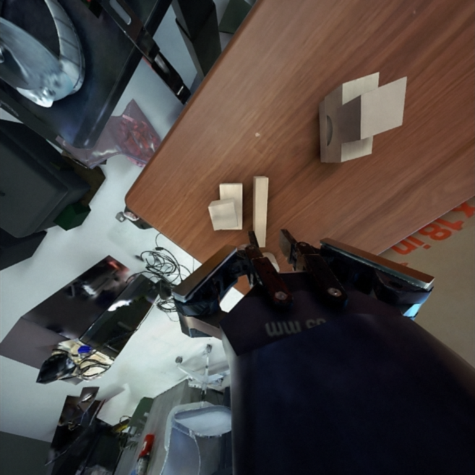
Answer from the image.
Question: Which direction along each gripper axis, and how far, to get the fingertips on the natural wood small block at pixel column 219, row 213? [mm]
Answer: In the end effector's frame, the offset from the fingertips to the natural wood small block at pixel column 219, row 213 is 52 millimeters left, 25 millimeters up and 15 millimeters forward.

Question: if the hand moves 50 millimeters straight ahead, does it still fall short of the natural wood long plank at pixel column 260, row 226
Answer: no

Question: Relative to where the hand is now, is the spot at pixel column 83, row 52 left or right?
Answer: To bring the tool in line with the spot at pixel column 83, row 52, nudge it left.

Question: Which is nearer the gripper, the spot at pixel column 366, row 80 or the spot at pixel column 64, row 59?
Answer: The fingertips lie closer to one of the spot at pixel column 64, row 59 and the spot at pixel column 366, row 80: the spot at pixel column 366, row 80.

